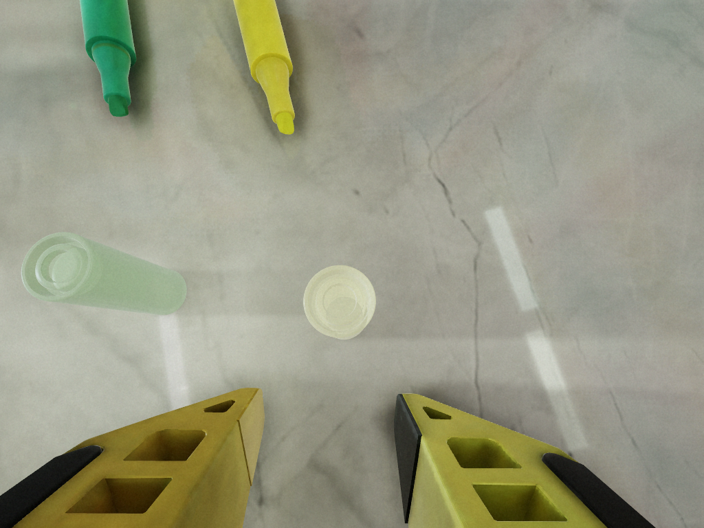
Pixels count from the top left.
The camera sees the green marker near (116,40) at a depth of 11.8 centimetres.
The depth at pixel (447,49) is 13.2 centimetres.
The estimated distance from the green marker near (116,40) to the yellow marker near (276,57) is 5.7 centimetres.
